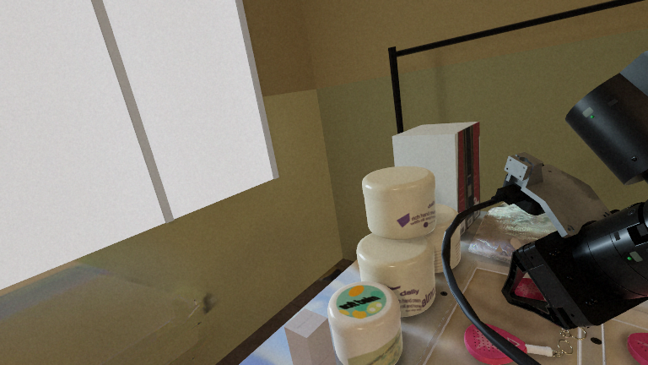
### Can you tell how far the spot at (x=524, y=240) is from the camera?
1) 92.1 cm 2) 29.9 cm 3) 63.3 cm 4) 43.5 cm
4

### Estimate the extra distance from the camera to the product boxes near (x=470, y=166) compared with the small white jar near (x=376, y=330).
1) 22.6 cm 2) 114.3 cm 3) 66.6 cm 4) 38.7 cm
1

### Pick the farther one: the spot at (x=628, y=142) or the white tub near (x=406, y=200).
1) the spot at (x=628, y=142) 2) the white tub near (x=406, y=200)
2

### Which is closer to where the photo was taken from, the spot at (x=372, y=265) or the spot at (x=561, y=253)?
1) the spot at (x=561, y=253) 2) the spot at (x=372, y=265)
1

